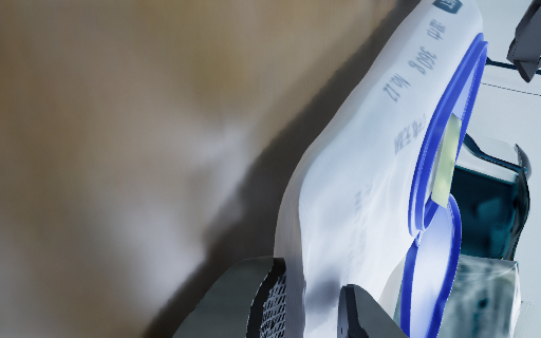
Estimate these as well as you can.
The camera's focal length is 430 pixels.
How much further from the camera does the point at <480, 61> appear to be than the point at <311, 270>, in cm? 11.2 cm
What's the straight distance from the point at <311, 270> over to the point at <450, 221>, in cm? 20.1 cm
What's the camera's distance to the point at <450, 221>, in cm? 27.4 cm
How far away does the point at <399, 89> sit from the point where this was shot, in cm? 12.8 cm
